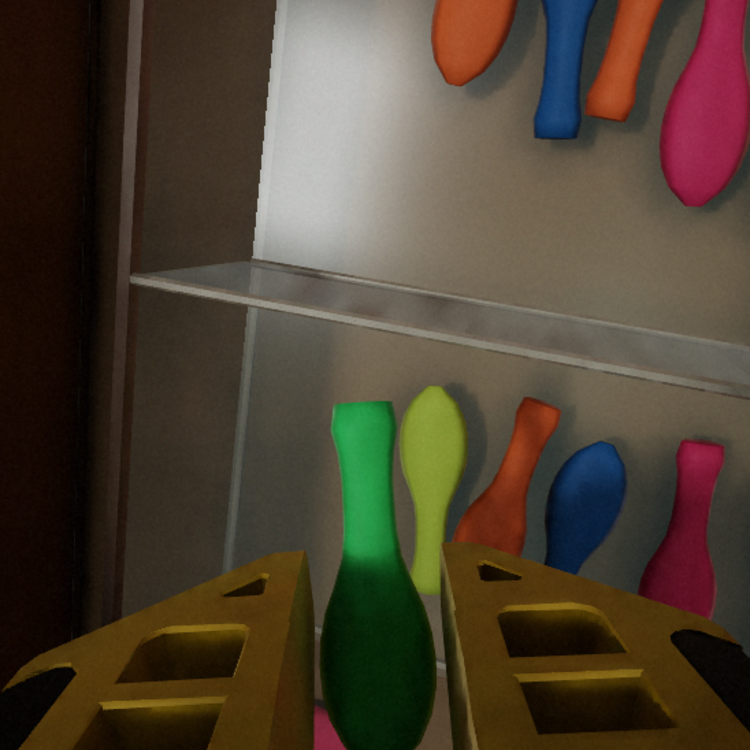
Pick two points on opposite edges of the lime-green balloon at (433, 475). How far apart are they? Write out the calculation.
Actual size ≈ 4.8 cm
Edge pixels: (433, 385), (433, 595)
Size in pixels = 595 − 385 = 210 px
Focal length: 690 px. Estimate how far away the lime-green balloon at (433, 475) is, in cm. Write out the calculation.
Distance from the camera = focal length × actual size / size in pixels = 690 × 4.8 / 210 = 15.8 cm
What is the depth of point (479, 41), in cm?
13.0
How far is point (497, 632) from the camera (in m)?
0.068
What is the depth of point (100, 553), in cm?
19.2
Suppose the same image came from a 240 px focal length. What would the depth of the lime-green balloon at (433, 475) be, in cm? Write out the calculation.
Distance from the camera = focal length × actual size / size in pixels = 240 × 4.8 / 210 = 5.5 cm
